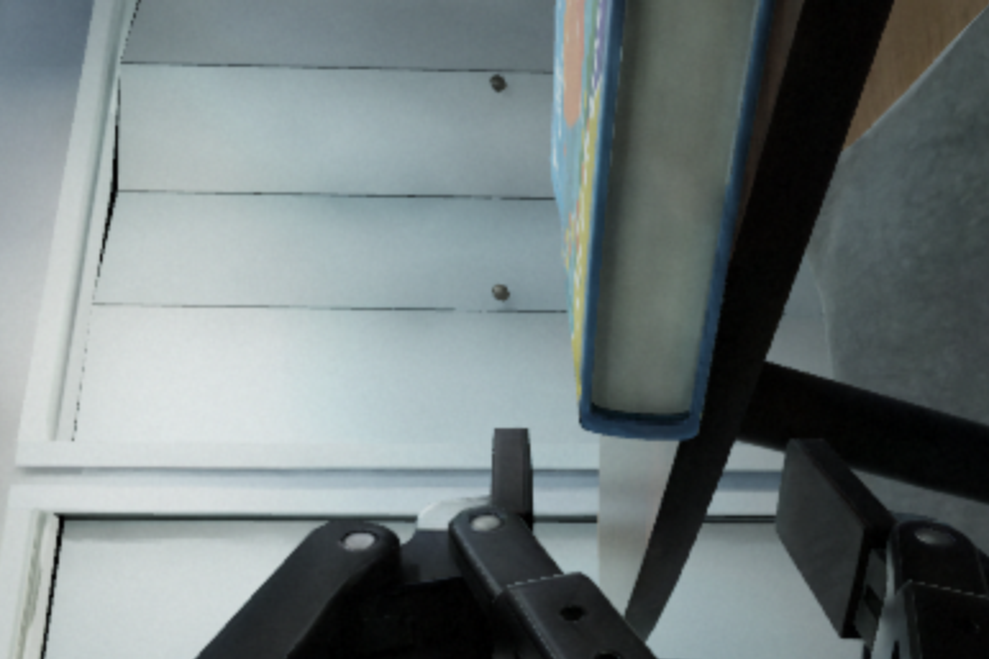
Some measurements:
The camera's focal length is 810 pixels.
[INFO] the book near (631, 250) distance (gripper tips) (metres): 0.049
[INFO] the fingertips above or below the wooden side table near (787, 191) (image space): below
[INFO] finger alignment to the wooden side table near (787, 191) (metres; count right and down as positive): (0.026, -0.055)
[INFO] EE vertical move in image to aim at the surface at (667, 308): up
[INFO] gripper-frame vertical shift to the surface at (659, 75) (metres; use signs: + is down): -0.077
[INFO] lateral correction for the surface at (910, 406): right
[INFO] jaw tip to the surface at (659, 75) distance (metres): 0.079
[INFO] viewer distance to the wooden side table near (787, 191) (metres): 0.164
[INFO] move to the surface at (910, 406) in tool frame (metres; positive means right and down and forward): (0.123, 0.037, 0.137)
